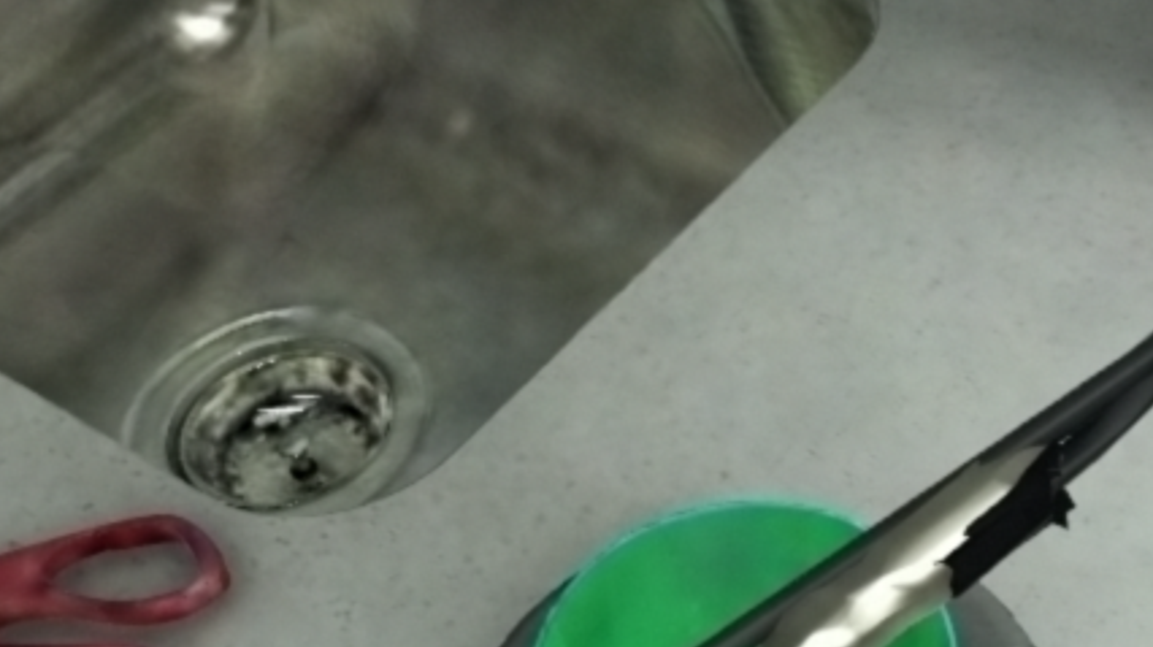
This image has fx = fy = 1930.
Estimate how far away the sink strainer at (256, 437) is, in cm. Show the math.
Real size ≈ 7.9 cm
Edges: (181, 463), (386, 394)
Apparent size = √((386 - 181)² + (463 - 394)²) = 216 px
Distance = focal length · real size / apparent size = 1930 · 7.9 / 216 = 70.6 cm
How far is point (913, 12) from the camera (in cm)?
58.2
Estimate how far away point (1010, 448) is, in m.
0.253
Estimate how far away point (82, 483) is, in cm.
49.6
